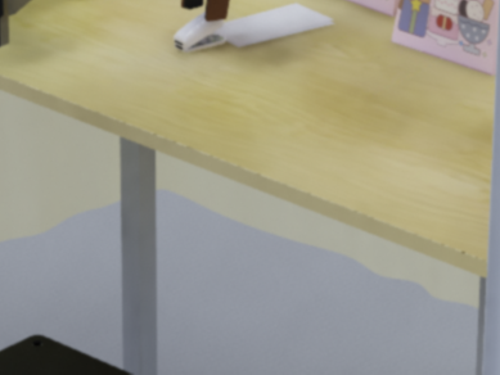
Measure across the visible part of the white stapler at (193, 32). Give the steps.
True span ≈ 5.9 cm
Opposite edges: (173, 38), (223, 25)
Span in pixels = √((223 − 173)² + (38 − 25)²) = 52 px
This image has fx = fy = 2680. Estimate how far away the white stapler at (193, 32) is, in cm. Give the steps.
Depth = focal length × true span / span in pixels = 2680 × 5.9 / 52 = 304.1 cm
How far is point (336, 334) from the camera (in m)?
3.995
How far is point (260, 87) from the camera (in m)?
2.921
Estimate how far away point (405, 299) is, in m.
4.107
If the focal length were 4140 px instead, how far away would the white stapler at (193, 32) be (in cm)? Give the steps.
Depth = focal length × true span / span in pixels = 4140 × 5.9 / 52 = 469.7 cm
